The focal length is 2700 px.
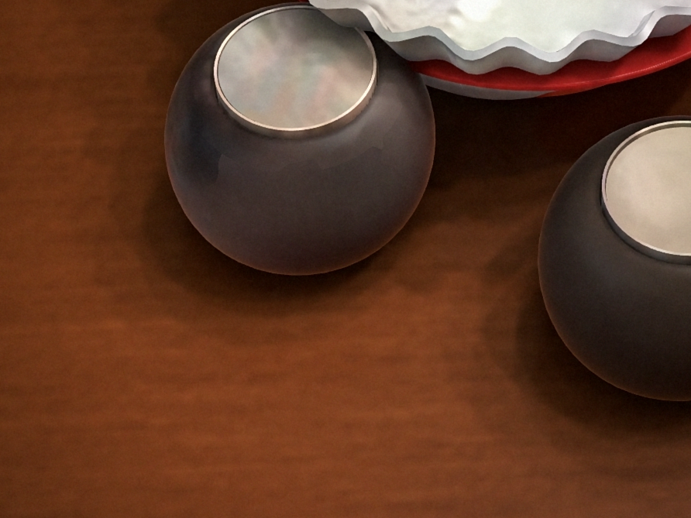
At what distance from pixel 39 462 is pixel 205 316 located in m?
0.059

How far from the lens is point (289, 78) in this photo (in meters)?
0.673

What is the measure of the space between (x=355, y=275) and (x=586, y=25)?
0.090m

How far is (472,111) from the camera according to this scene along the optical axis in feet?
2.410

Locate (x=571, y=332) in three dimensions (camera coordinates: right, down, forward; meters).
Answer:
(0.055, 0.018, 0.658)

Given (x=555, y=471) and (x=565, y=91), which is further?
(x=565, y=91)

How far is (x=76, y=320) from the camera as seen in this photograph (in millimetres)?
699

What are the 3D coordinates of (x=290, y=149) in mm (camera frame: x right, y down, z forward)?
(-14, -27, 663)

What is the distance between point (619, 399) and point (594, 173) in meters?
0.062

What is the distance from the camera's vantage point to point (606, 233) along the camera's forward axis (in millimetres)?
643

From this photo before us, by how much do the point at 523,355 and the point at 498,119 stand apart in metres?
0.077

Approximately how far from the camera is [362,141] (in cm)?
66.6

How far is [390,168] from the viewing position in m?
0.671

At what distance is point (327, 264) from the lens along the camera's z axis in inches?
26.97

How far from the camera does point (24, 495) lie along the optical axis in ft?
2.196

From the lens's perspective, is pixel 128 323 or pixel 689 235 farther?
pixel 128 323
